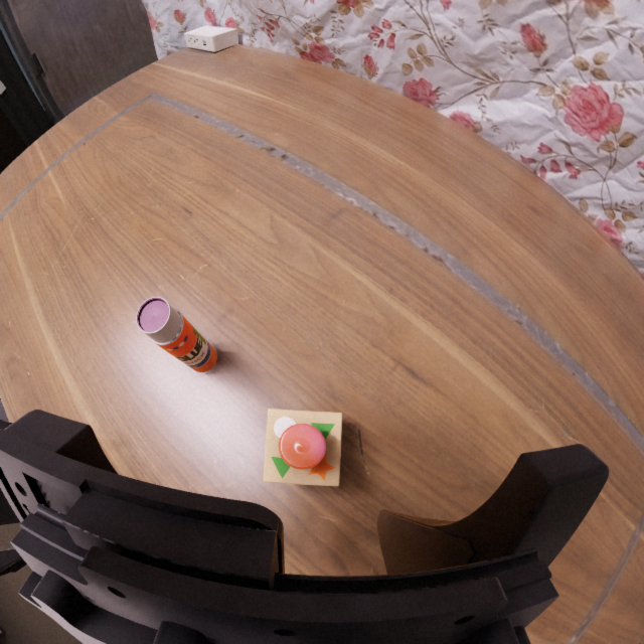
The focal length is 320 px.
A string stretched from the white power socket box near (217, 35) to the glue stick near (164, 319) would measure 724 millimeters.
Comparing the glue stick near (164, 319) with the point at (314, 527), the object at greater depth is the point at (314, 527).
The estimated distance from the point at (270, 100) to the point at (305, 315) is 379 millimeters.
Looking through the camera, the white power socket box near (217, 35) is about 477 millimeters away.
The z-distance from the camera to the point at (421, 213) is 326 millimeters.
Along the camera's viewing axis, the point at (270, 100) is 414 millimeters out.
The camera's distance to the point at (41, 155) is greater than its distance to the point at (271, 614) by 375 millimeters.
